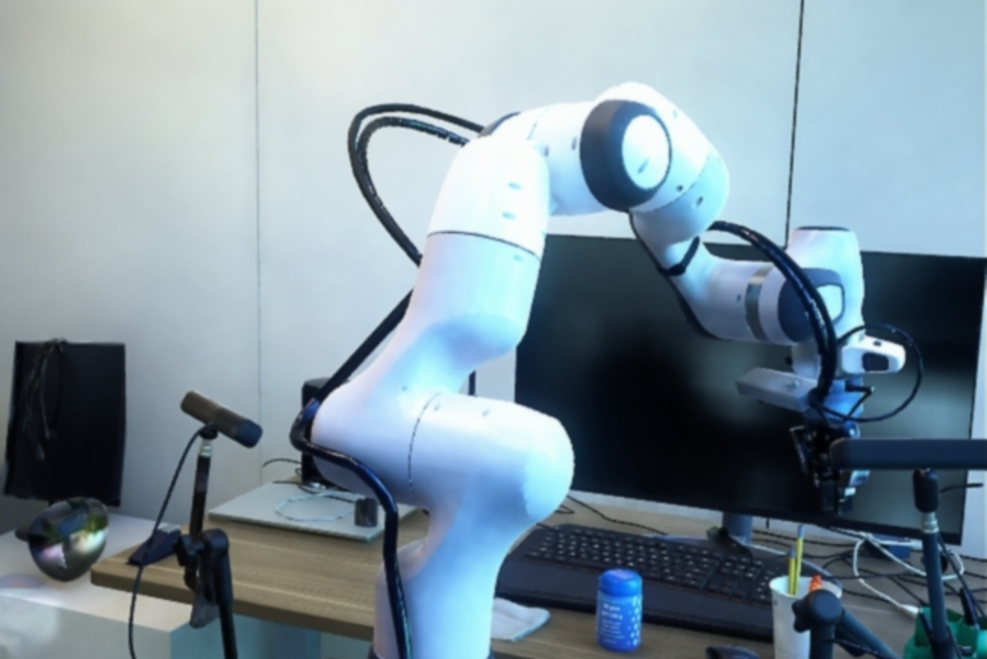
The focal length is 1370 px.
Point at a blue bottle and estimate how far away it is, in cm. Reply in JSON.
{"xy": [618, 627], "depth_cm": 180.4}
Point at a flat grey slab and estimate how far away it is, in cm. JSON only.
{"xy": [344, 530], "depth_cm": 226.6}
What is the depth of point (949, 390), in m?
1.965
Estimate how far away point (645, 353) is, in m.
2.171
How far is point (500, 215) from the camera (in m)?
1.243
